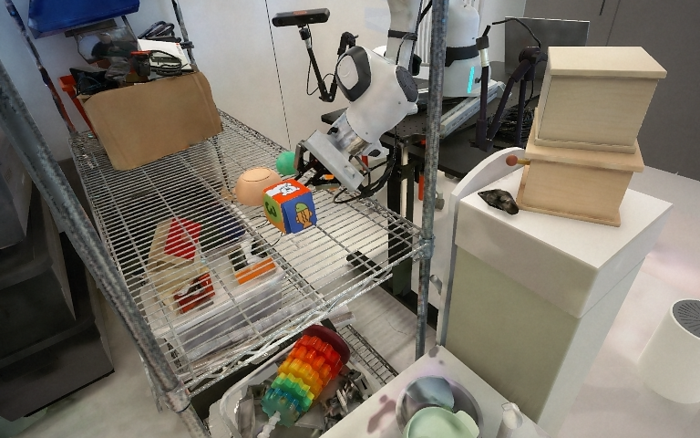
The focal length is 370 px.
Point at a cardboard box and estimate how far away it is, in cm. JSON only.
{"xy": [167, 109], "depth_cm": 116.0}
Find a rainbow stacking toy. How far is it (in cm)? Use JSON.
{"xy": [275, 403], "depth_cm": 86.9}
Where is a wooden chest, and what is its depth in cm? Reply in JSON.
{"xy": [615, 101], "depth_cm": 50.3}
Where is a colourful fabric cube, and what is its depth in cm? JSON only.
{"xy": [294, 205], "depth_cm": 75.7}
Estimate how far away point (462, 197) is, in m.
0.656
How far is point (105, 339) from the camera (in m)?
1.383
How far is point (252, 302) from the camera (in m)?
1.285
